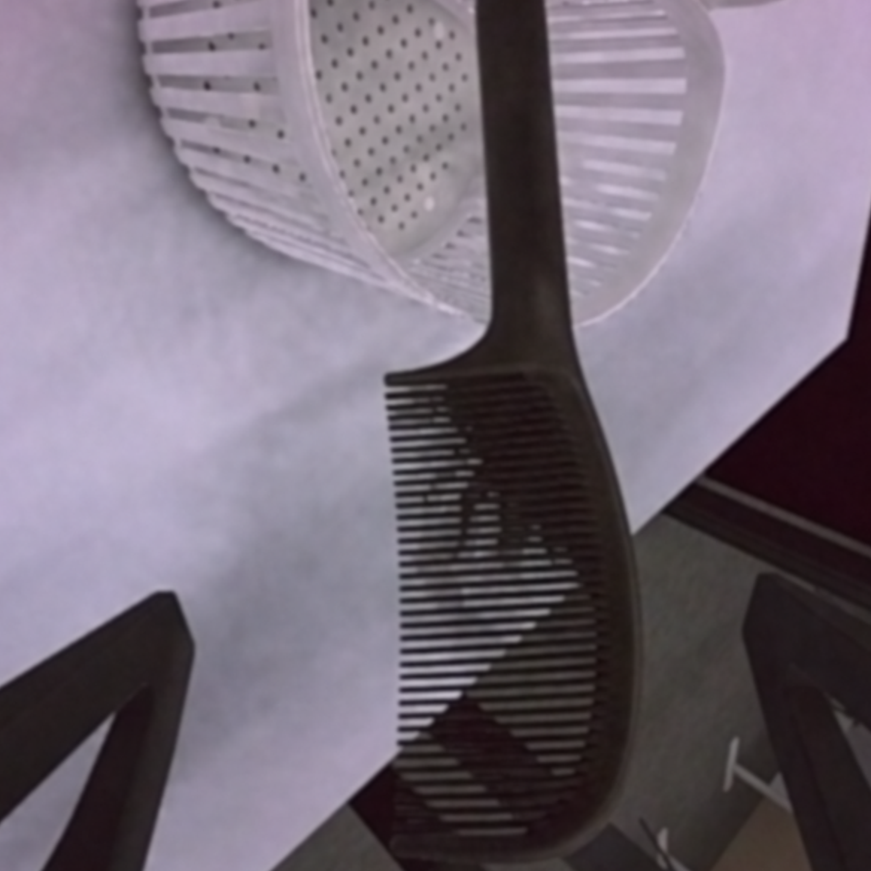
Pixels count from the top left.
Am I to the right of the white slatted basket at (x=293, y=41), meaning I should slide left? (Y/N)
Y.
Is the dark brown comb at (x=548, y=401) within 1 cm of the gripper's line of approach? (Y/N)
N.
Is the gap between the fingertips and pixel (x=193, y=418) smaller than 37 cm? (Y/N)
Y.
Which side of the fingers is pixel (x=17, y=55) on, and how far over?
Left by 10.4 cm.
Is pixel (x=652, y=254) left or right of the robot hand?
Right.
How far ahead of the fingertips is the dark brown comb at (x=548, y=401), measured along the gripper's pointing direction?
5.5 cm.
